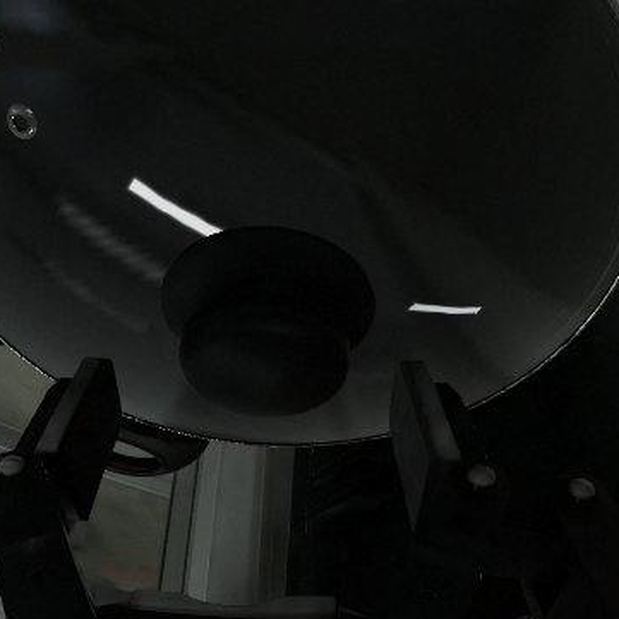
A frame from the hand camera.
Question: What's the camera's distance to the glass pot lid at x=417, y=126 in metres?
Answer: 0.121 m

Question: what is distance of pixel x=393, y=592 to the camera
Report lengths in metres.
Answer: 0.070 m

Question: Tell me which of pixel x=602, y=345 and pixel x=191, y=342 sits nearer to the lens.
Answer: pixel x=191, y=342

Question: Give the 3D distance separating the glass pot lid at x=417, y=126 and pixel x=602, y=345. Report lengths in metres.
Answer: 0.287 m

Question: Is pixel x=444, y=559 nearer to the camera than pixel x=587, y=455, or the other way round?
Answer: pixel x=444, y=559

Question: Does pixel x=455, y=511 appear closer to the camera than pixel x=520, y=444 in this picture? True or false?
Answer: true

